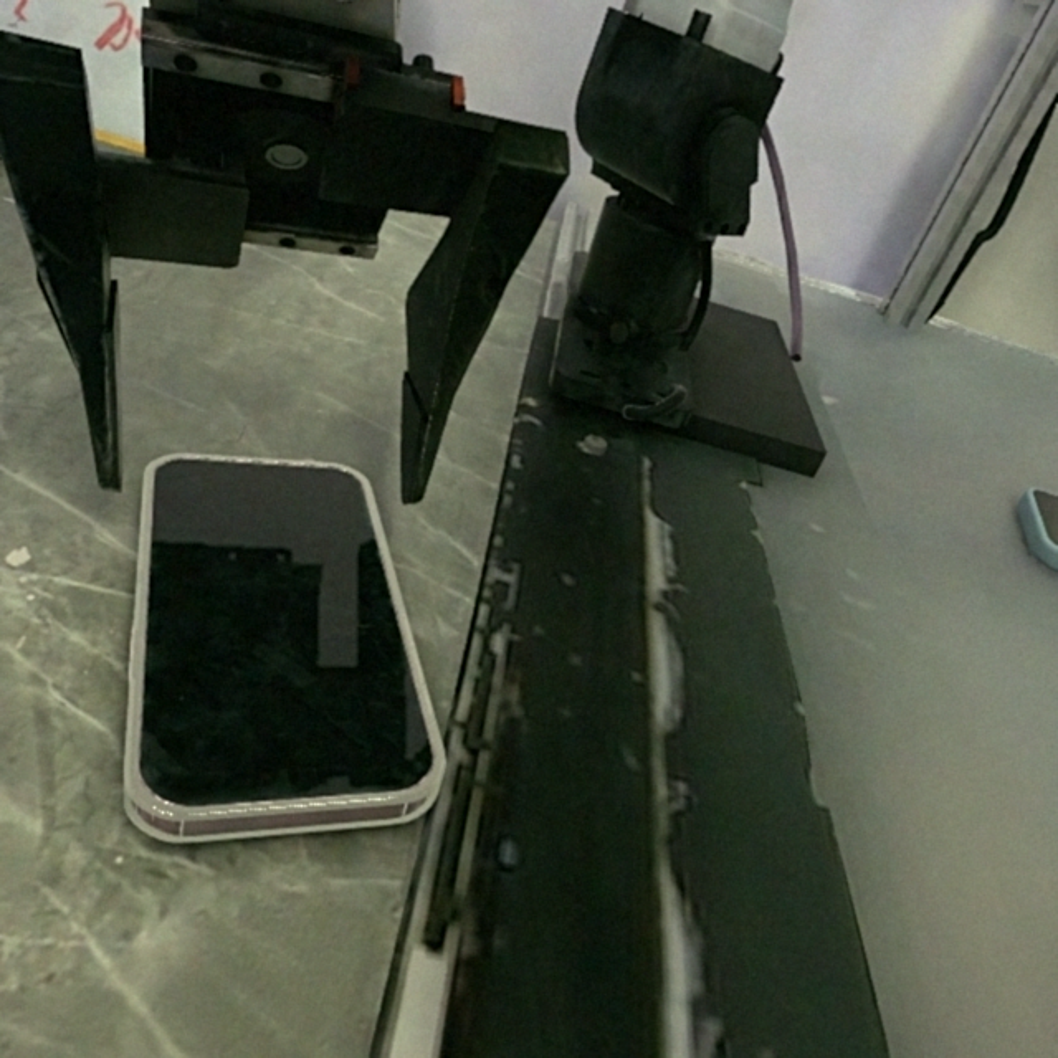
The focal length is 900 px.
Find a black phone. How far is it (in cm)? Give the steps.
Location: (258, 662)
Edges: (131, 648), (416, 648)
Size in pixels = 416 − 131 = 285 px
True size ≈ 7.5 cm
Distance = focal length × true size / size in pixels = 900 × 7.5 / 285 = 23.7 cm
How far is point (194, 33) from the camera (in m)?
0.22
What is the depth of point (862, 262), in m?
0.78
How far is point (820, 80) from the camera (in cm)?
69.8
